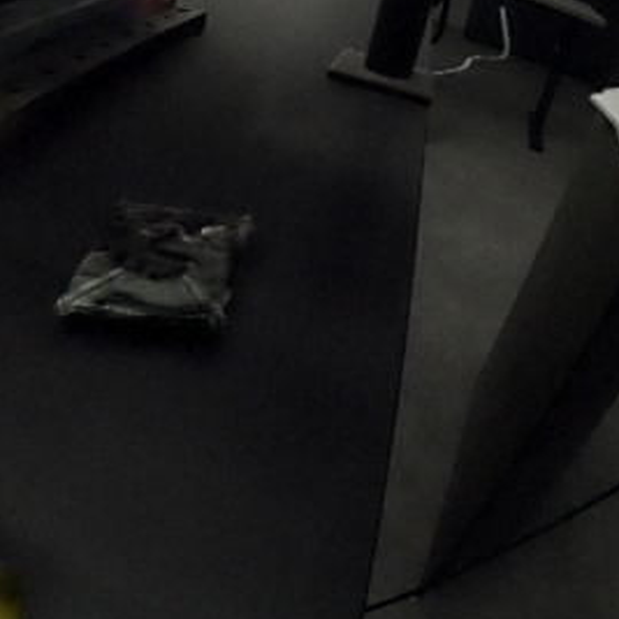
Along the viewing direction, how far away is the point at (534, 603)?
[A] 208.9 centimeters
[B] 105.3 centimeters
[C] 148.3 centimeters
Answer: B
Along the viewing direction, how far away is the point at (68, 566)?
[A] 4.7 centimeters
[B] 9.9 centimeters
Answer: B
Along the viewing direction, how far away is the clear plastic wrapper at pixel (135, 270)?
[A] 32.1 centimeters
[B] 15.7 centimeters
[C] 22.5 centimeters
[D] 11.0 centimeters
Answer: B
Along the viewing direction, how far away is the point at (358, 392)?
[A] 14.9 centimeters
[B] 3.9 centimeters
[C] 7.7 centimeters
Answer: A
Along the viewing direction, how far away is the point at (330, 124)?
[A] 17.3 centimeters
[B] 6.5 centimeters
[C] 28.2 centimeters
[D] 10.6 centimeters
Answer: C
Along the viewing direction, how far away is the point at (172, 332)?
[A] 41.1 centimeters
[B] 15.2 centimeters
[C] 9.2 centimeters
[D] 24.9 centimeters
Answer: B
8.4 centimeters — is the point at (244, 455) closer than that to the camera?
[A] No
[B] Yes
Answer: A
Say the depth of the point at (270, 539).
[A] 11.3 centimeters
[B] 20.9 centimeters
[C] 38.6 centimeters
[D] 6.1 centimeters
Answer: A
